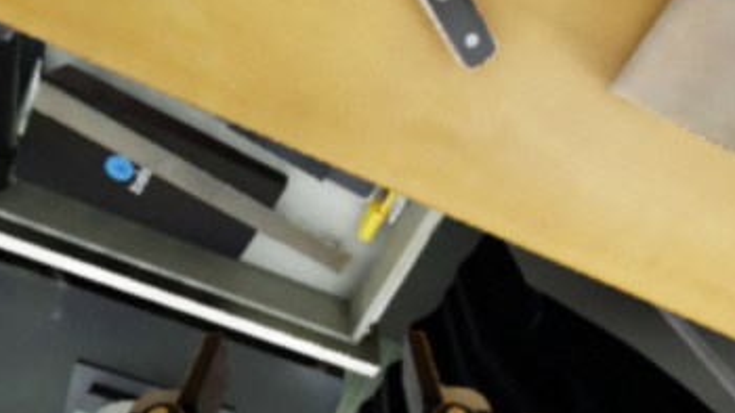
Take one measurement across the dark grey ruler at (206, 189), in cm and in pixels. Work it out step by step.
True size ≈ 30.1 cm
Edge pixels: (35, 92), (344, 267)
Size in pixels = √((344 - 35)² + (267 - 92)²) = 355 px
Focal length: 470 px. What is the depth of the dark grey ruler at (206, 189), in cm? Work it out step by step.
Distance = focal length · true size / size in pixels = 470 · 30.1 / 355 = 39.9 cm
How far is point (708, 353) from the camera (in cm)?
114.7
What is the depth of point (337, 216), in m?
0.472
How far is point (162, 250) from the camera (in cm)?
46.1
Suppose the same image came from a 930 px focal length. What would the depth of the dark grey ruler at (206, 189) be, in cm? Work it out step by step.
Distance = focal length · true size / size in pixels = 930 · 30.1 / 355 = 78.9 cm
